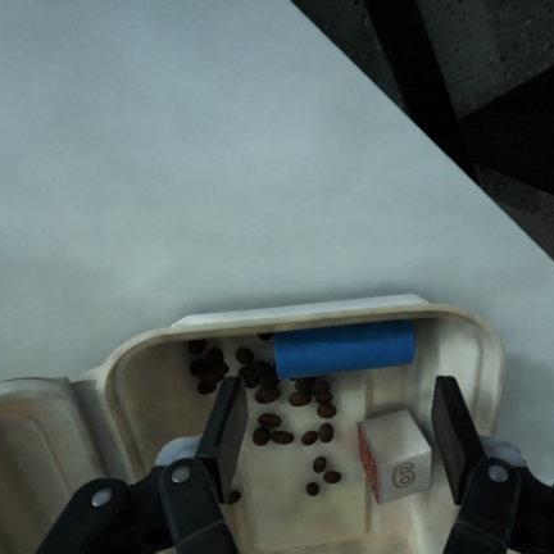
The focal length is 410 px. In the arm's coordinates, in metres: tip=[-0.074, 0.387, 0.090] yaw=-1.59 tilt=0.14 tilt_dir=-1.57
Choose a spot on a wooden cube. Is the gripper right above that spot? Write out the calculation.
Wooden cube: at (380, 450)
Going straight down, the gripper lands at: (335, 361)
Offset right in the image ≈ 0.023 m
Offset up in the image ≈ -0.061 m
Image right, in the arm's axes = (cos(yaw), sin(yaw)) = (cos(-1.59), sin(-1.59)) = (-0.019, -1.000)
Image up, in the arm's axes = (-sin(yaw), cos(yaw)) = (1.000, -0.019)
Move = offset right × image right + offset up × image up = 0.023 × (-0.019, -1.000) + (-0.061) × (1.000, -0.019) = (-0.061, -0.022) m
Target = tip + move = (-0.074, 0.387) + (-0.061, -0.022) = (-0.135, 0.365) m
Length of the move = √((-0.061)² + (-0.022)²) = 0.065 m
Lined up (within 0.02 m)? 0.065 ≥ 0.02, so no
